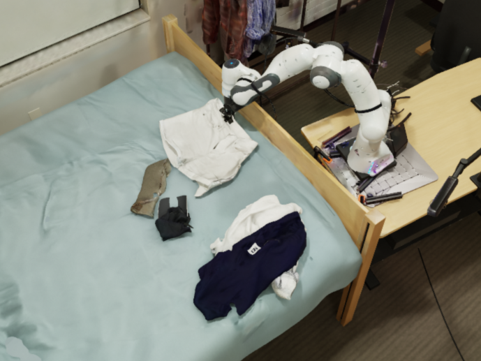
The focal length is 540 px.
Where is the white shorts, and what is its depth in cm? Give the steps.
Pixel: (206, 133)
Opposite edges: (173, 166), (235, 121)
Size in the image = √((235 − 173)² + (166 − 121)²) = 77 px
Real size ≈ 36.8 cm
Distance = focal length × real size ÷ size in the image = 540 × 36.8 ÷ 77 = 258.1 cm
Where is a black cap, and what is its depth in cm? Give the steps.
Pixel: (168, 226)
Opposite edges: (155, 221), (189, 214)
Size in the image = √((189 − 155)² + (221 − 214)²) = 35 px
Real size ≈ 15.1 cm
Distance = focal length × real size ÷ size in the image = 540 × 15.1 ÷ 35 = 233.0 cm
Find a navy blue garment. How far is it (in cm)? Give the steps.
Pixel: (276, 252)
Opposite edges: (199, 309), (302, 223)
Size in the image = √((302 − 199)² + (309 − 223)²) = 134 px
Real size ≈ 54.9 cm
Distance = focal length × real size ÷ size in the image = 540 × 54.9 ÷ 134 = 221.2 cm
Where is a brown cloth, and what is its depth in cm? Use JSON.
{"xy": [158, 176], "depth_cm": 245.4}
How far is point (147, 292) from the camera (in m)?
2.13
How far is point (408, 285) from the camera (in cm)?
305.6
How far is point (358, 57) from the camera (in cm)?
265.0
